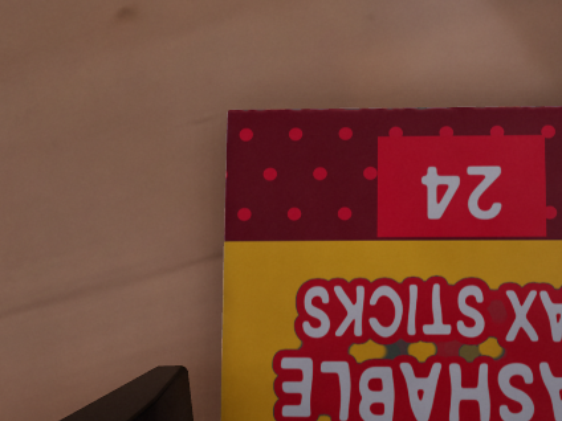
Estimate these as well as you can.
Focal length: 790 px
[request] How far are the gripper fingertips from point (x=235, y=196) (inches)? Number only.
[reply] 1.8
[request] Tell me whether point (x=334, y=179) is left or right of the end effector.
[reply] left
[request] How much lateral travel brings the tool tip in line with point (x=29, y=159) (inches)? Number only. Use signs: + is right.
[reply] -3.1
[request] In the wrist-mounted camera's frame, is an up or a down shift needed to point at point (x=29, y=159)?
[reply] up
